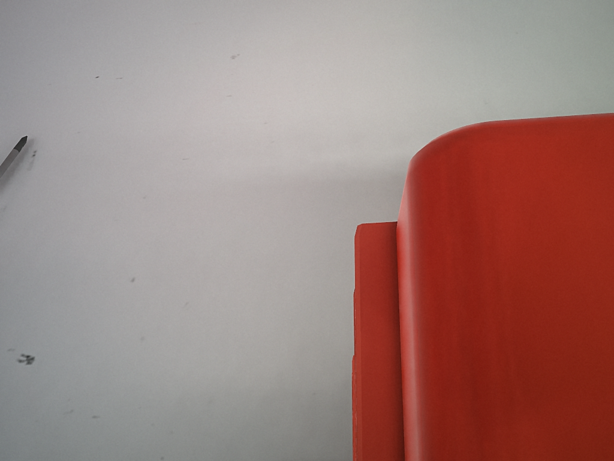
Question: how far away is point [92, 451] from the camera in this shot
Answer: 21.8 cm

Question: Camera distance of point [281, 354]?
Answer: 23.1 cm

Question: Check whether the distance from the camera to point [263, 447] is below 9 cm.
Answer: No

